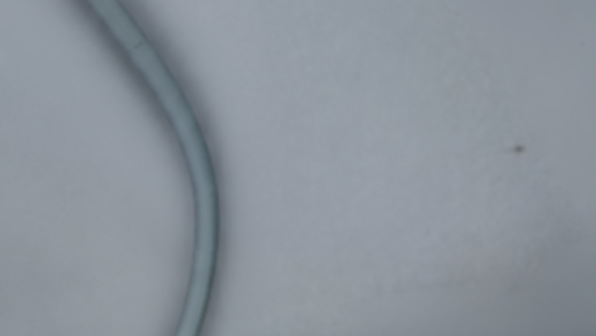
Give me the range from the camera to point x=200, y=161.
About 141 mm.
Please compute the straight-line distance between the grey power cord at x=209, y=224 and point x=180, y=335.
About 34 mm.
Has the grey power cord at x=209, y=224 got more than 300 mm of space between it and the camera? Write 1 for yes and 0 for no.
0
